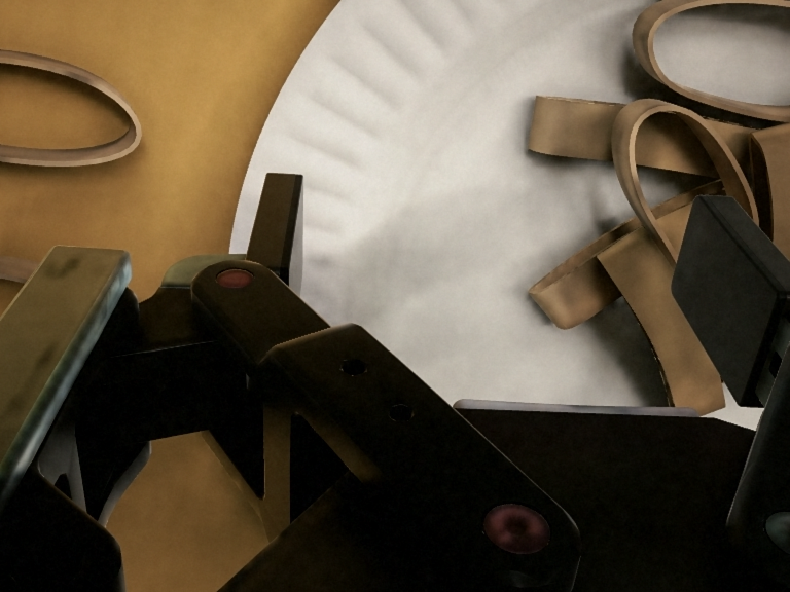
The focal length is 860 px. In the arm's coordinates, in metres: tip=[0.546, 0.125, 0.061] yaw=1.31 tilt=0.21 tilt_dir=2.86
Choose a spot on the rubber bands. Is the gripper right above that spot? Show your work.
Rubber bands: pixel (644, 50)
Going straight down, the gripper lands at: (464, 172)
Gap right in the image ≈ 0.036 m
Gap up in the image ≈ 0.031 m
Image right, in the arm's axes = (cos(yaw), sin(yaw)) = (cos(1.31), sin(1.31)) = (0.258, 0.966)
Image up, in the arm's axes = (-sin(yaw), cos(yaw)) = (-0.966, 0.258)
Move = gap right × image right + gap up × image up = 0.036 × (0.258, 0.966) + 0.031 × (-0.966, 0.258) = (-0.021, 0.043) m
Goal = tip + move = (0.546, 0.125) + (-0.021, 0.043) = (0.525, 0.168) m
Distance to move = √((-0.021)² + 0.043²) = 0.048 m
Lined up (within 0.02 m)? 0.048 ≥ 0.02, so no
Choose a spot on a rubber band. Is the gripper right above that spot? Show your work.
Rubber band: pixel (573, 130)
Going straight down, the gripper lands at: (464, 172)
Gap right in the image ≈ 0.023 m
Gap up in the image ≈ 0.013 m
Image right, in the arm's axes = (cos(yaw), sin(yaw)) = (cos(1.31), sin(1.31)) = (0.258, 0.966)
Image up, in the arm's axes = (-sin(yaw), cos(yaw)) = (-0.966, 0.258)
Move = gap right × image right + gap up × image up = 0.023 × (0.258, 0.966) + 0.013 × (-0.966, 0.258) = (-0.007, 0.026) m
Goal = tip + move = (0.546, 0.125) + (-0.007, 0.026) = (0.539, 0.151) m
Distance to move = √((-0.007)² + 0.026²) = 0.027 m
Lined up (within 0.02 m)? 0.027 ≥ 0.02, so no
